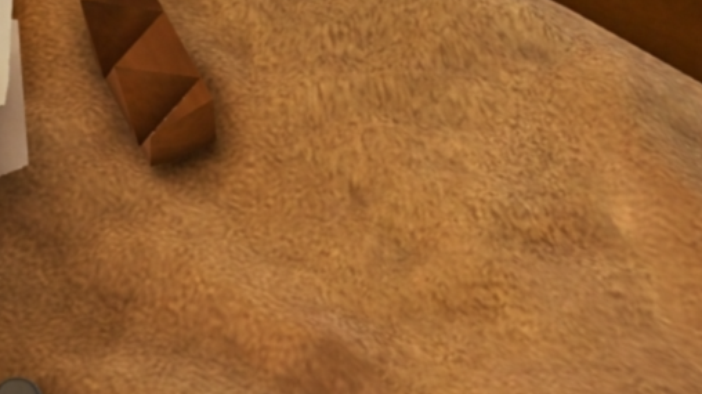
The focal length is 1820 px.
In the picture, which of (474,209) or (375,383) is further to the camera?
(474,209)

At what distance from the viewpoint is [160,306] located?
0.498 meters

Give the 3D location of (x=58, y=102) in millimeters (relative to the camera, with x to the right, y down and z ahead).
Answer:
(-86, -28, 541)

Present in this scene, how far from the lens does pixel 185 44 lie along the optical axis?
553mm

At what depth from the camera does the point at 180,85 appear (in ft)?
1.718

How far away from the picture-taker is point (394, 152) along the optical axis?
0.523 m

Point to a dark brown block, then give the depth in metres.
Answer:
(169, 109), 0.527 metres

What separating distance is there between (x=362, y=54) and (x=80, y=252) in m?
0.106

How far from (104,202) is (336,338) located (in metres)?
0.085

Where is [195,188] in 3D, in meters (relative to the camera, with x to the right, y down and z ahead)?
(-0.044, -0.002, 0.522)

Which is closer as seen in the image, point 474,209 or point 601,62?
point 474,209

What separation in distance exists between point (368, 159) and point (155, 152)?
0.198 ft

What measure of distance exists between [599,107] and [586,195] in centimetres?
3.1

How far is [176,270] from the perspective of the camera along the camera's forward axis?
499mm

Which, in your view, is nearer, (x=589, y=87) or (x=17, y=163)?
(x=17, y=163)

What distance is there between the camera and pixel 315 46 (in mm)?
553

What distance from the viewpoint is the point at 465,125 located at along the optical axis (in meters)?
0.532

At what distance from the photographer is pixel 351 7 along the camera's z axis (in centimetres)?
56.2
